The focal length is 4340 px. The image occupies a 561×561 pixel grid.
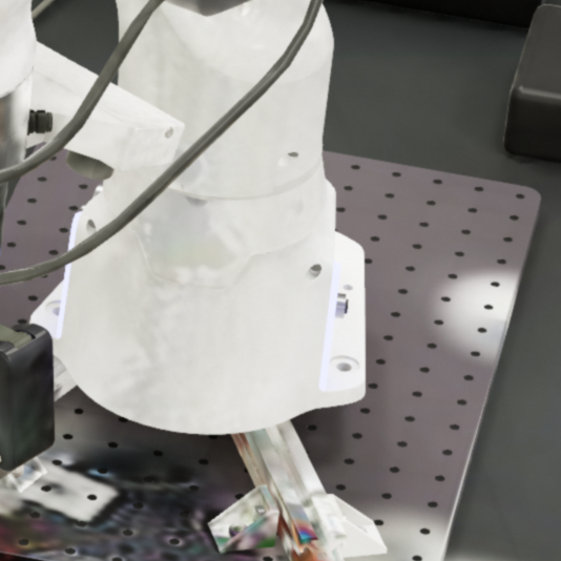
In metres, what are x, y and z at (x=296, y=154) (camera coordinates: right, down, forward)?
(0.008, -0.065, 2.257)

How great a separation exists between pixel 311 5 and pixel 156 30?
500 millimetres

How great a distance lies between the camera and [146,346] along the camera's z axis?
229.8 centimetres

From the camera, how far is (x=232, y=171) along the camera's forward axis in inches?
88.09

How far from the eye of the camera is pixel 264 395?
231.2 centimetres

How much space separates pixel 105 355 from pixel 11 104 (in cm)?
59.3

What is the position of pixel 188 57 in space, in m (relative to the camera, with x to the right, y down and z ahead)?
(-0.047, -0.113, 2.205)

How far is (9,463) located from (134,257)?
1.615 ft

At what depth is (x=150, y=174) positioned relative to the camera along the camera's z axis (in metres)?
2.25

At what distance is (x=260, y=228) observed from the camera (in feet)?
7.41

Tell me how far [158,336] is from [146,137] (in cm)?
50.0

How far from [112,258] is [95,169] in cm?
48.3

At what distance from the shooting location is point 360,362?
2.37m

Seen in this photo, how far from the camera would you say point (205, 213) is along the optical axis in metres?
2.25

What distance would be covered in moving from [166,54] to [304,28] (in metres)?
0.51

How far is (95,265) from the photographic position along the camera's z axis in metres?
2.31

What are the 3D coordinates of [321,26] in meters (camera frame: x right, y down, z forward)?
(0.021, -0.131, 2.240)

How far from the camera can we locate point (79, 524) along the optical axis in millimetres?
2306
